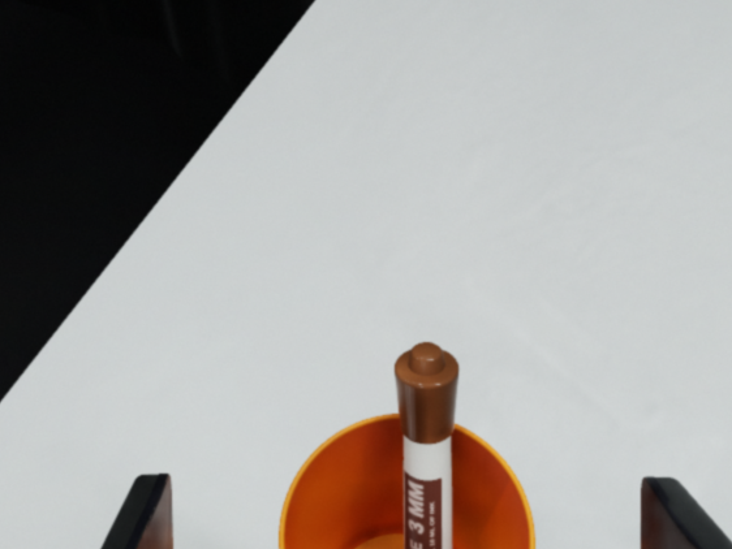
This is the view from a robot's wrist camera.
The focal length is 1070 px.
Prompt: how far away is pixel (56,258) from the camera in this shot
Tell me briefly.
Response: Looks like 1.584m.

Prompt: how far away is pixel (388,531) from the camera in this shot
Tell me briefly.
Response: Looks like 0.411m.

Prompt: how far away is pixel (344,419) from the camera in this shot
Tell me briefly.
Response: Looks like 0.634m.

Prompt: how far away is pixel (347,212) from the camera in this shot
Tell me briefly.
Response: Looks like 0.713m.

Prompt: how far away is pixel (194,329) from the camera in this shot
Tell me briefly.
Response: Looks like 0.666m.

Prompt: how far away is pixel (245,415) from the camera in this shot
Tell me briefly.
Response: Looks like 0.635m.

